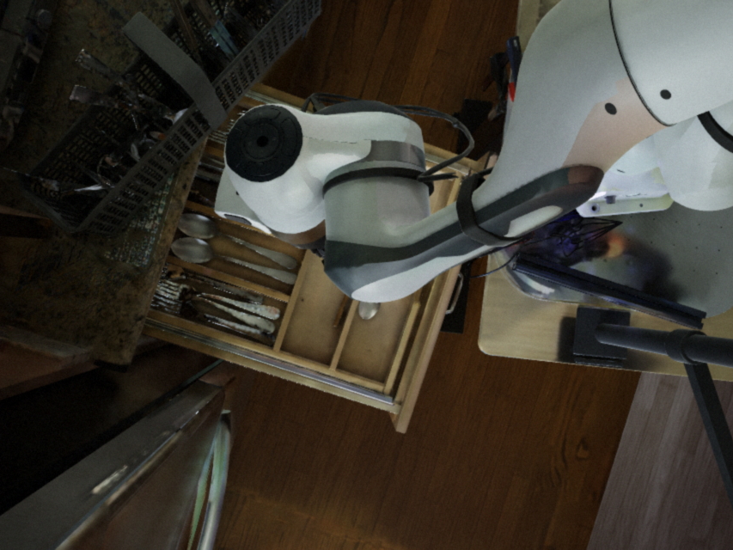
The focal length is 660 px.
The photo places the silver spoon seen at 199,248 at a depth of 109 cm.
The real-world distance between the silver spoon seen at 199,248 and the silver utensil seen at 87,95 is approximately 33 cm.
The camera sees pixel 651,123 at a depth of 42 cm.
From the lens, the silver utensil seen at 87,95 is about 82 cm away.
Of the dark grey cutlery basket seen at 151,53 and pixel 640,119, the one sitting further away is the dark grey cutlery basket seen at 151,53.
